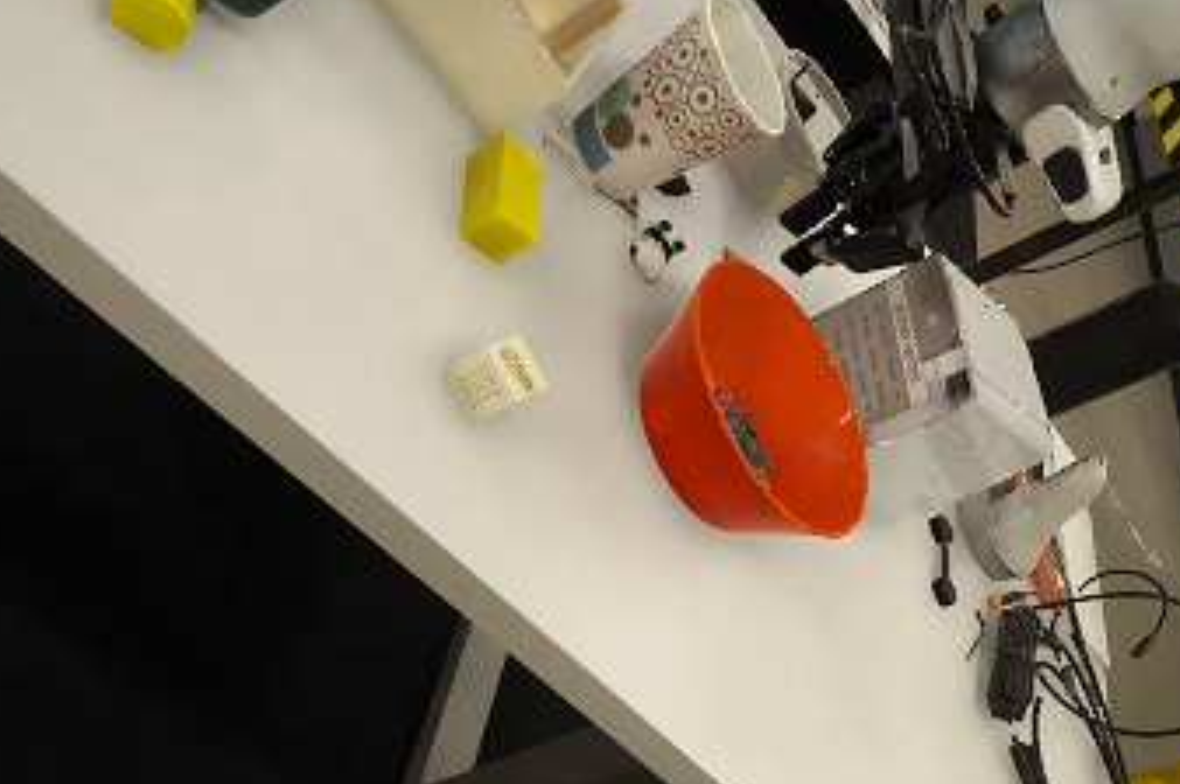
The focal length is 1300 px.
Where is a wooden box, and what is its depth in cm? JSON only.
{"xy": [519, 82], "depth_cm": 69.3}
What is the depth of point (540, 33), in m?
0.81
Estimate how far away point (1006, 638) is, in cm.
105.3
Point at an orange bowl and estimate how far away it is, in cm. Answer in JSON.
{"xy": [733, 334], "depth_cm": 81.8}
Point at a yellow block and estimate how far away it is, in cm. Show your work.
Position in the image: (488, 229)
Opposite edges: (497, 264), (505, 129)
Size in pixels = sqrt((505 - 497)^2 + (264 - 129)^2) = 135 px
Real size: about 7.1 cm
Distance from the camera = focal length * real size / size in pixels = 1300 * 7.1 / 135 = 68.4 cm
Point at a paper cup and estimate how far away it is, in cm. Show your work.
Position in the image: (625, 127)
Opposite edges: (574, 147), (766, 51)
Size in pixels = sqrt((766 - 574)^2 + (147 - 51)^2) = 215 px
Real size: about 13.2 cm
Distance from the camera = focal length * real size / size in pixels = 1300 * 13.2 / 215 = 79.8 cm
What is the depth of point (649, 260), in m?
0.80
